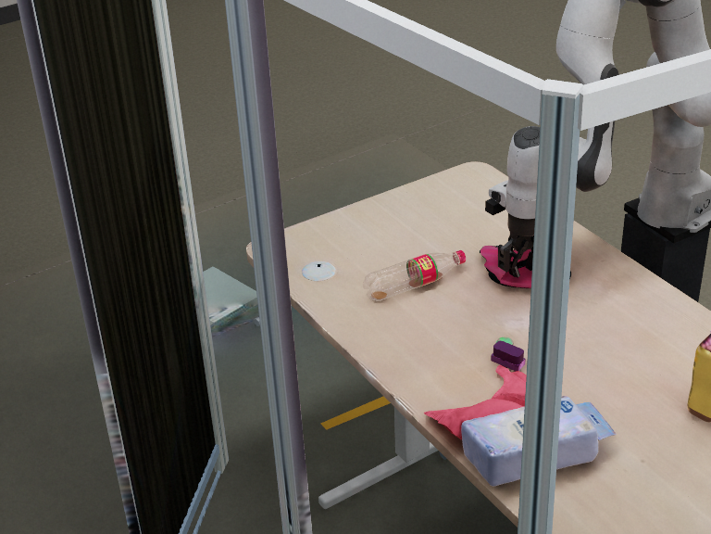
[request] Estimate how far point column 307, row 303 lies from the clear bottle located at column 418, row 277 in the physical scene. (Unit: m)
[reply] 0.25
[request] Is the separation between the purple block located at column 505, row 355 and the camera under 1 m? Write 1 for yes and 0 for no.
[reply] 0
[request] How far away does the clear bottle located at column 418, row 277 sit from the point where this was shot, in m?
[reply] 2.56
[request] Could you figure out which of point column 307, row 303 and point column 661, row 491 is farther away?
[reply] point column 307, row 303
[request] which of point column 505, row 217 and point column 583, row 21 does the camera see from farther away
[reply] point column 505, row 217
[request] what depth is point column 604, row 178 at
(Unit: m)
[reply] 2.41
